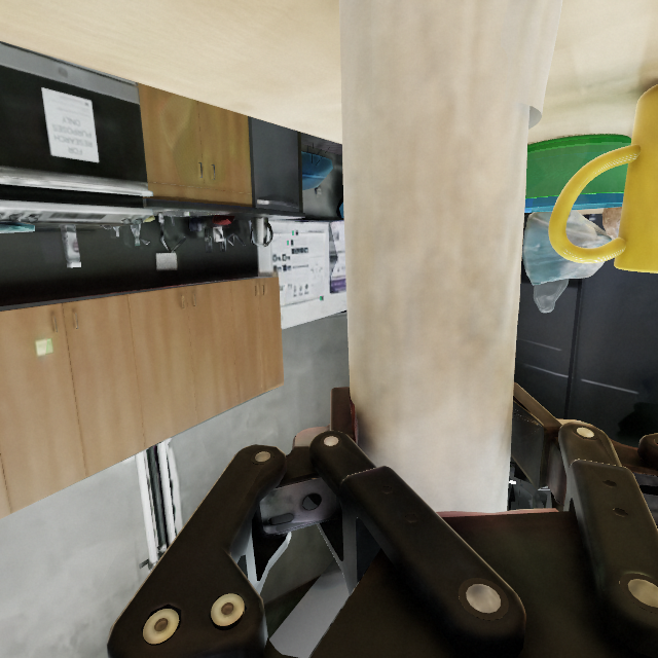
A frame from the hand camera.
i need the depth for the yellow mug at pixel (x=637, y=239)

It's about 23.7 cm away.

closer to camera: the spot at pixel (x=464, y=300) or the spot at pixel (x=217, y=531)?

The spot at pixel (x=217, y=531) is closest.

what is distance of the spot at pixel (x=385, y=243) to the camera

11.7 cm or so.

